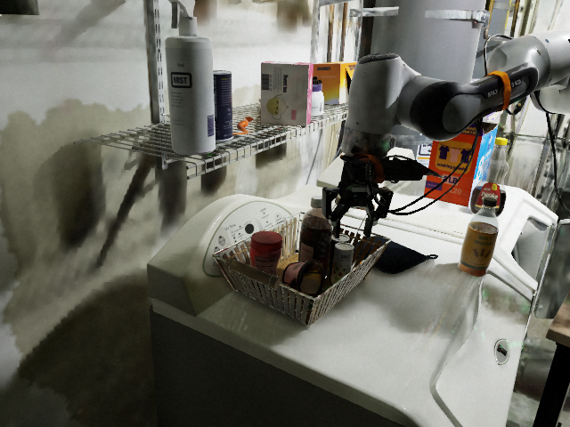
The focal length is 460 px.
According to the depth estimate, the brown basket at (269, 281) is 30.7 inches from the camera.
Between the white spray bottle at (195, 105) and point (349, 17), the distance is 58.3 inches.
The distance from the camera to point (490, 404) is 31.5 inches.
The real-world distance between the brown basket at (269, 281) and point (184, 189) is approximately 24.1 inches.
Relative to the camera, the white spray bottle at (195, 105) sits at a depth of 31.7 inches.
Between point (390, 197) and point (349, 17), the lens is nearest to point (390, 197).
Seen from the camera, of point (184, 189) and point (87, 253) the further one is point (184, 189).
